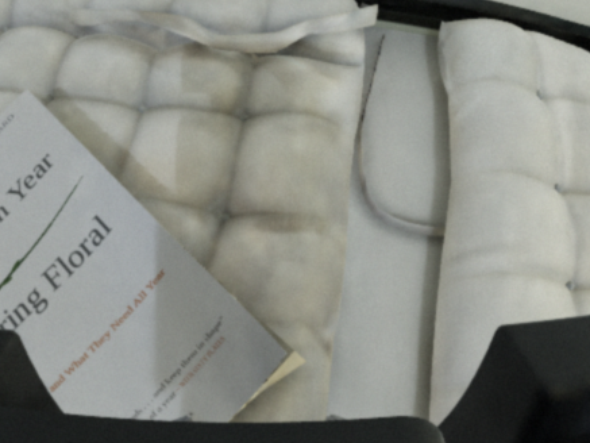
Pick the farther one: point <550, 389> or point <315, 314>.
Point <315, 314>
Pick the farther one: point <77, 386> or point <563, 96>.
Point <563, 96>
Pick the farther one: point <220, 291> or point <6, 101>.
Point <6, 101>
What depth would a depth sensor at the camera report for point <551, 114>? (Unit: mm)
330 millimetres
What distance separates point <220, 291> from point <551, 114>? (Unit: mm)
260 millimetres
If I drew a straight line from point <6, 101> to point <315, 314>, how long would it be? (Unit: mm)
245 millimetres
